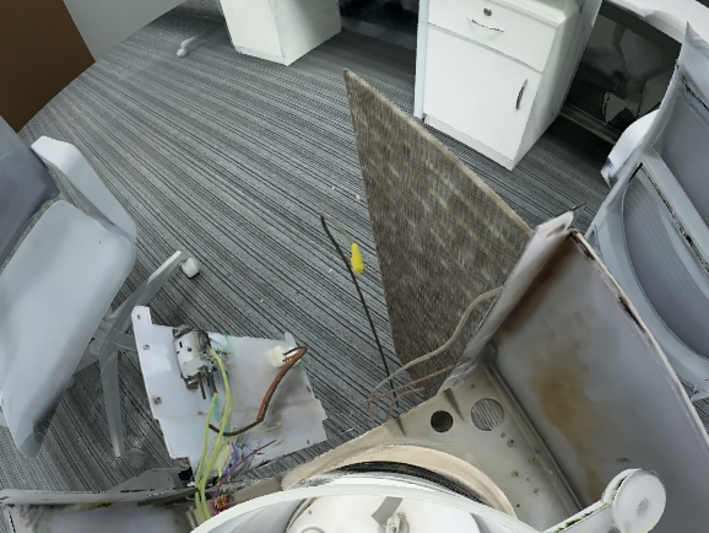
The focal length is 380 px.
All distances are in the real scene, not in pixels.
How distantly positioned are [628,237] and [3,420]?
1.399m

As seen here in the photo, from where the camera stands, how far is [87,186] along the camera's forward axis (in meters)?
0.618

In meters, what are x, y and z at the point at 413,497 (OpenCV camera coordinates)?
(0.015, 0.063, 0.090)

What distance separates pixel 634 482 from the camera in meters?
0.101

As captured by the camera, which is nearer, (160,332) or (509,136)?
(160,332)

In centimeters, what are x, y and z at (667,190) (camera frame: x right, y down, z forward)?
(49.2, -13.2, 45.1)

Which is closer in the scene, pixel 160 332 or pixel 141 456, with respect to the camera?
pixel 160 332

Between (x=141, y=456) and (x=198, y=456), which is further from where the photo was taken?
(x=141, y=456)

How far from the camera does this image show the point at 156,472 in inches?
26.57

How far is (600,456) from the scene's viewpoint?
18.4cm

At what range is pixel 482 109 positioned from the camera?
1.134 metres

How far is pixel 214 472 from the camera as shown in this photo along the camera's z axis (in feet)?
1.018

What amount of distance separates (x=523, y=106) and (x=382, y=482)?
3.783 feet

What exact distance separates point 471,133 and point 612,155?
2.446ft

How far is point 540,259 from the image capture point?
168 millimetres

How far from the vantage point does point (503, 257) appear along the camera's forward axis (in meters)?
0.233

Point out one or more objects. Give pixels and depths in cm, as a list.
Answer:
- white cabinet [463, 100]: 116.3 cm
- brown electrical wire [301, 354]: 49.9 cm

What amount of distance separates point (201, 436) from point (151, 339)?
10.7 centimetres
